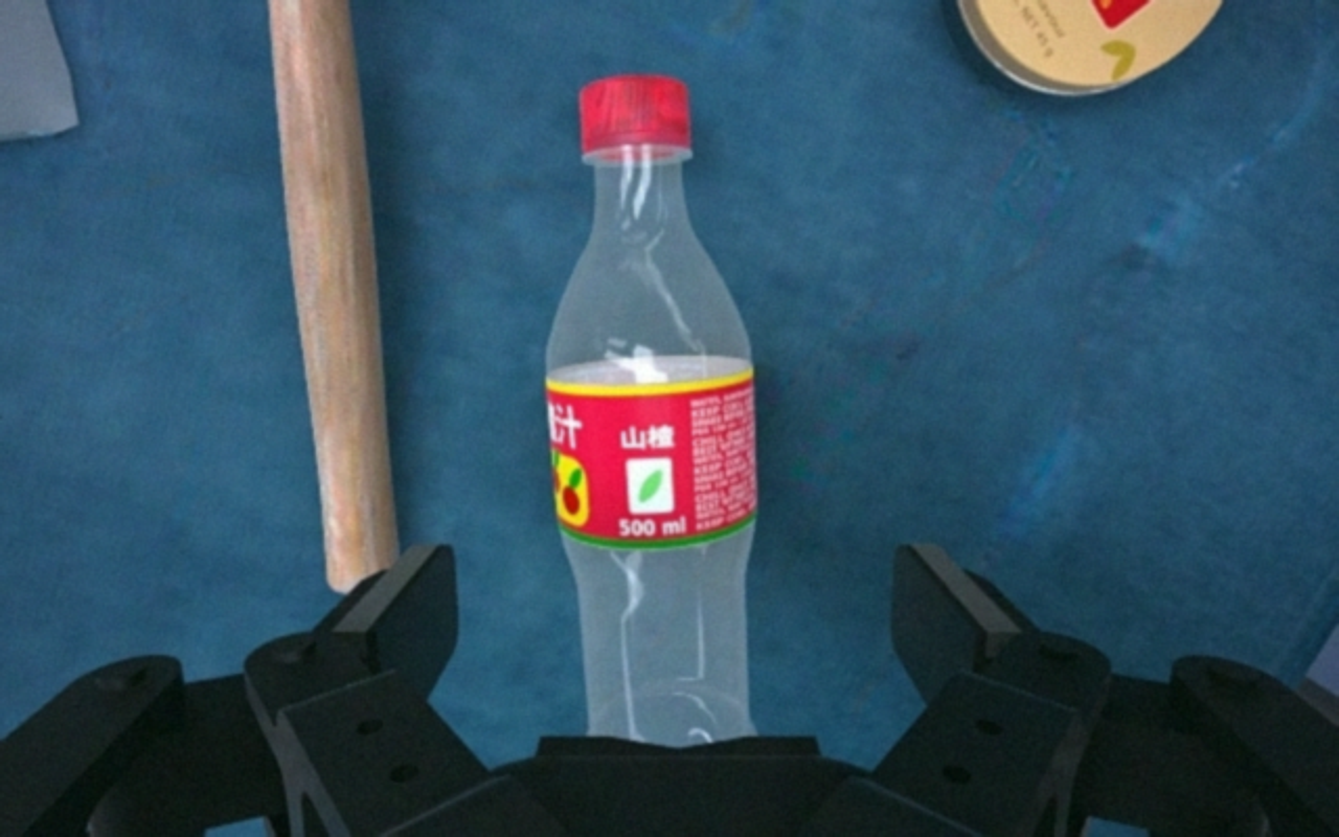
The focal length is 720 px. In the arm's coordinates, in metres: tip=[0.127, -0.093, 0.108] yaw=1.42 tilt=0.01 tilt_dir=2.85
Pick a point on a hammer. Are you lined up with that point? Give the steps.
Hammer: pixel (331, 157)
Where the gripper would land: (672, 500)
Offset right in the picture ≈ -0.095 m
Offset up in the picture ≈ 0.092 m
Picture right, in the arm's axes = (cos(yaw), sin(yaw)) = (cos(1.42), sin(1.42)) = (0.150, 0.989)
Picture up, in the arm's axes = (-sin(yaw), cos(yaw)) = (-0.989, 0.150)
Move = offset right × picture right + offset up × picture up = -0.095 × (0.150, 0.989) + 0.092 × (-0.989, 0.150) = (-0.105, -0.080) m
Goal = tip + move = (0.127, -0.093) + (-0.105, -0.080) = (0.022, -0.173) m
Length of the move = √((-0.105)² + (-0.080)²) = 0.132 m
Lined up (within 0.02 m)? 0.132 ≥ 0.02, so no
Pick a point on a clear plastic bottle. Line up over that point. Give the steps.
Clear plastic bottle: pixel (628, 415)
Where the gripper would land: (672, 500)
Offset right in the picture ≈ -0.012 m
Offset up in the picture ≈ 0.024 m
Picture right, in the arm's axes = (cos(yaw), sin(yaw)) = (cos(1.42), sin(1.42)) = (0.150, 0.989)
Picture up, in the arm's axes = (-sin(yaw), cos(yaw)) = (-0.989, 0.150)
Move = offset right × picture right + offset up × picture up = -0.012 × (0.150, 0.989) + 0.024 × (-0.989, 0.150) = (-0.026, -0.008) m
Goal = tip + move = (0.127, -0.093) + (-0.026, -0.008) = (0.101, -0.101) m
Length of the move = √((-0.026)² + (-0.008)²) = 0.027 m
Lined up to begin with (within 0.02 m)? 0.027 ≥ 0.02, so no
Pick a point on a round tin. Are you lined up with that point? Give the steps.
Round tin: pixel (978, 63)
Where the gripper would land: (672, 500)
Offset right in the picture ≈ 0.095 m
Offset up in the picture ≈ 0.125 m
Picture right, in the arm's axes = (cos(yaw), sin(yaw)) = (cos(1.42), sin(1.42)) = (0.150, 0.989)
Picture up, in the arm's axes = (-sin(yaw), cos(yaw)) = (-0.989, 0.150)
Move = offset right × picture right + offset up × picture up = 0.095 × (0.150, 0.989) + 0.125 × (-0.989, 0.150) = (-0.109, 0.113) m
Goal = tip + move = (0.127, -0.093) + (-0.109, 0.113) = (0.018, 0.020) m
Length of the move = √((-0.109)² + 0.113²) = 0.157 m
Lined up (within 0.02 m)? 0.157 ≥ 0.02, so no
